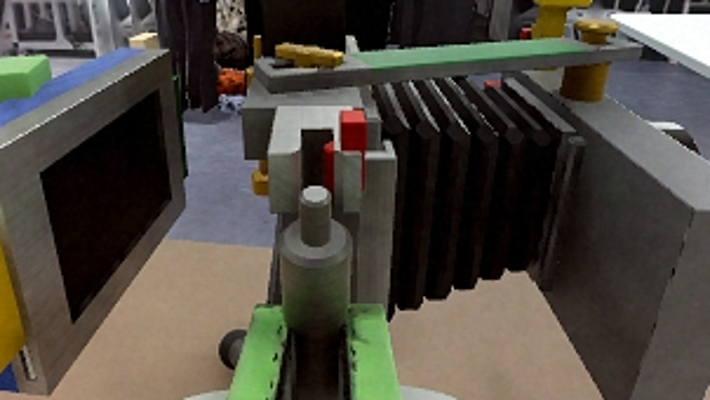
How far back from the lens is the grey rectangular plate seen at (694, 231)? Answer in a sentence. The camera's distance to the grey rectangular plate seen at (694, 231) comes out to 0.102 m.
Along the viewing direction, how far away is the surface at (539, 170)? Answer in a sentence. The surface at (539, 170) has a depth from the camera of 0.143 m.
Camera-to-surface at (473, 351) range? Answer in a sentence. Looking through the camera, the surface at (473, 351) is about 0.318 m away.
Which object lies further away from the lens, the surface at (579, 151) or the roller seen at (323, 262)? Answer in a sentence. Depth comparison of the surface at (579, 151) and the roller seen at (323, 262): the farther is the surface at (579, 151).
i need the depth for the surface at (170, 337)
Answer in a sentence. The camera's distance to the surface at (170, 337) comes out to 0.315 m.
